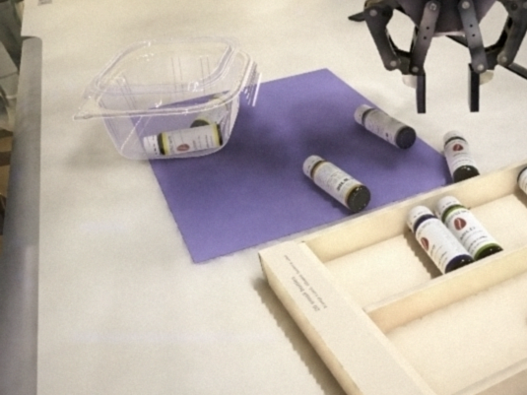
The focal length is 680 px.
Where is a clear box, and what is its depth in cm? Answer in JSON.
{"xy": [173, 98], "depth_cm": 82.0}
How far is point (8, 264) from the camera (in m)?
0.56
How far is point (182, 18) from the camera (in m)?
1.16
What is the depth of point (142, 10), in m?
1.23
